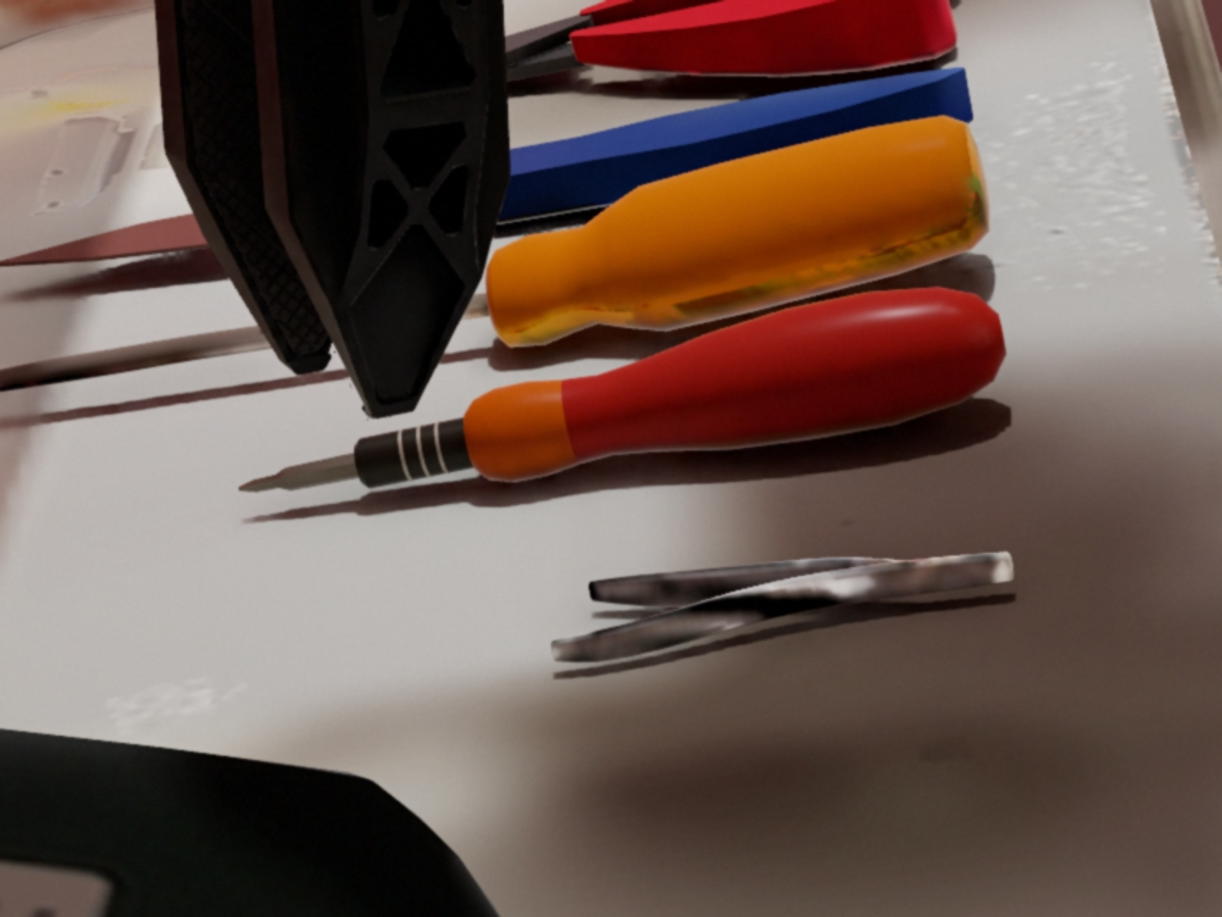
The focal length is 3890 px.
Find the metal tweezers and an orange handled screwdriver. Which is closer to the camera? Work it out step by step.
Metal tweezers: pixel (720, 598), depth ≈ 60.4 cm
Orange handled screwdriver: pixel (831, 202), depth ≈ 69.9 cm
Depths: 60.4 < 69.9
Answer: metal tweezers
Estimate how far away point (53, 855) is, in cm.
30.9
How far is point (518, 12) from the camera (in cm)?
90.0
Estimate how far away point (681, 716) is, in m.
0.588
